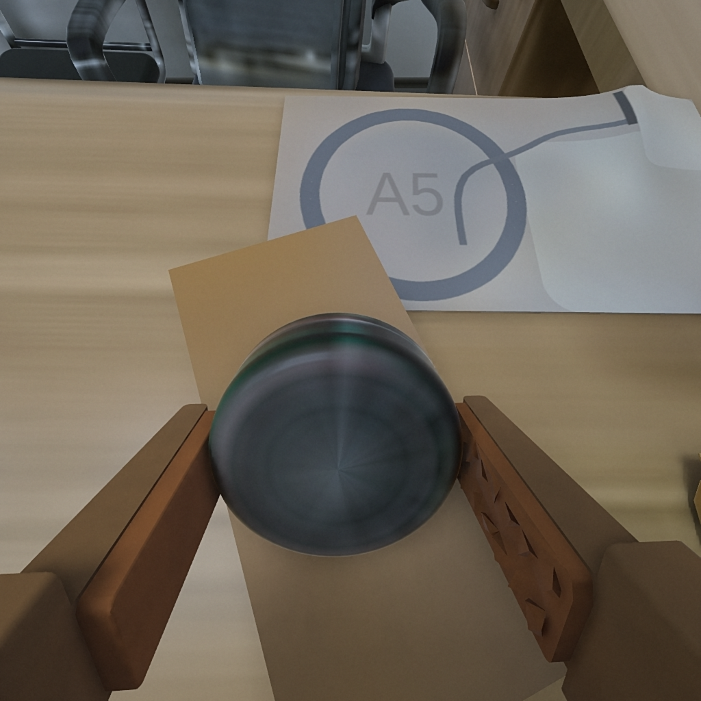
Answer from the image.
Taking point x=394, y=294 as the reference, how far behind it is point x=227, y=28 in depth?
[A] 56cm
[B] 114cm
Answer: A
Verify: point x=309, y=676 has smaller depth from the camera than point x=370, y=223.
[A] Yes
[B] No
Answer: A
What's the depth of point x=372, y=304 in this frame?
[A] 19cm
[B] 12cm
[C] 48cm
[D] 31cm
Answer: B
